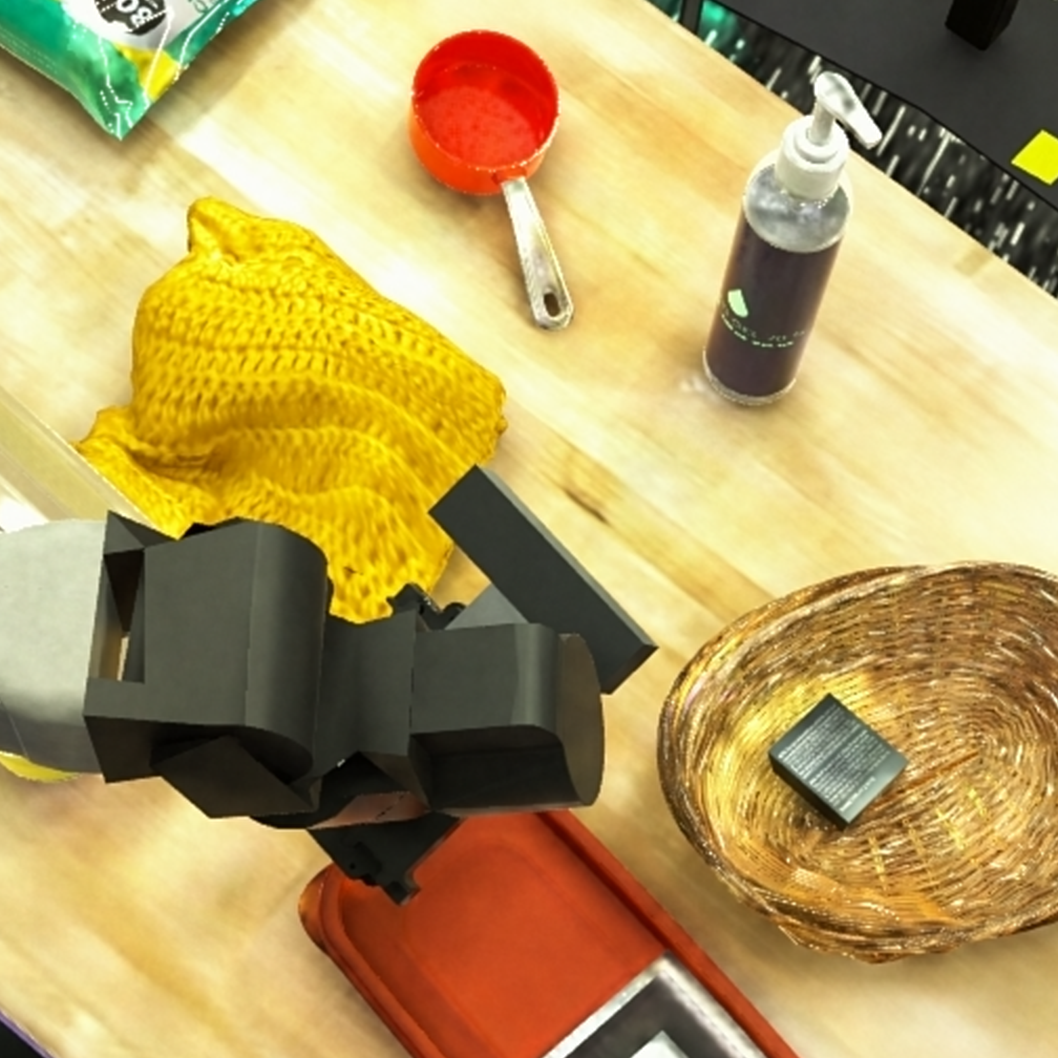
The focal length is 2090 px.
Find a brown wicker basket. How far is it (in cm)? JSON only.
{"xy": [744, 775], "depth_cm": 90.4}
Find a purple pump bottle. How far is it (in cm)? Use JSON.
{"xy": [758, 368], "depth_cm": 98.7}
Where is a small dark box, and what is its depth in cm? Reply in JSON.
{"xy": [813, 750], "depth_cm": 90.5}
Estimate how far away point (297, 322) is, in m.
0.916
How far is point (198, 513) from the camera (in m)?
0.936
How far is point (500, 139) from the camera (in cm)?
105.3
